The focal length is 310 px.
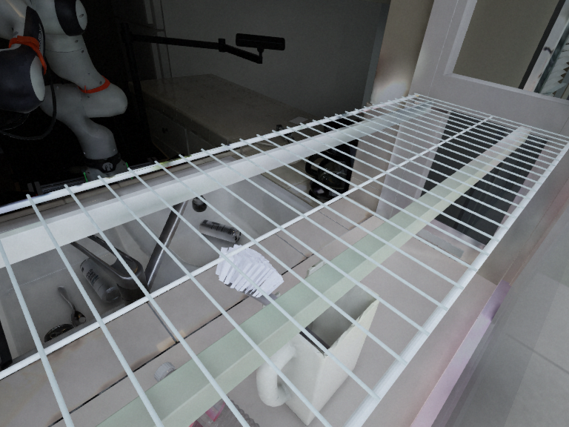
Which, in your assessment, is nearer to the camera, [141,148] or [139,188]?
[139,188]

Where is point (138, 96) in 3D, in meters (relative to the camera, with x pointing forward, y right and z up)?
(1.515, -0.676, 0.544)

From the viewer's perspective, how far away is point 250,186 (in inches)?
47.17

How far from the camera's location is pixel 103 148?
3.894ft

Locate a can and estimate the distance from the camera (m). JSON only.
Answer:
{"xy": [227, 230], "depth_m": 1.203}

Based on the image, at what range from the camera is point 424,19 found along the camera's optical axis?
60.3 cm

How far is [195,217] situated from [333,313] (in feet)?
2.981

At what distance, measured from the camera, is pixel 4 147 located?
52.07 inches

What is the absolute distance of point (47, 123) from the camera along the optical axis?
1829 mm

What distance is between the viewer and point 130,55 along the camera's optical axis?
1414 millimetres

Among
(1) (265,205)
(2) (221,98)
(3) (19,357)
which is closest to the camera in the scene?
(3) (19,357)

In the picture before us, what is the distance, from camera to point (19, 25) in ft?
2.037

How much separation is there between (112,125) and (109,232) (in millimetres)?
898

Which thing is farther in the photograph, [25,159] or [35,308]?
[25,159]

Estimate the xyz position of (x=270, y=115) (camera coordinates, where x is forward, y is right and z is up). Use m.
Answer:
(1.719, -0.069, 0.534)

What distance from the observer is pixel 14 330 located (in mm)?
835

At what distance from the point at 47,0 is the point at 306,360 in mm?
997

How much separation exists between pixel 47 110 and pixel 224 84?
127.0cm
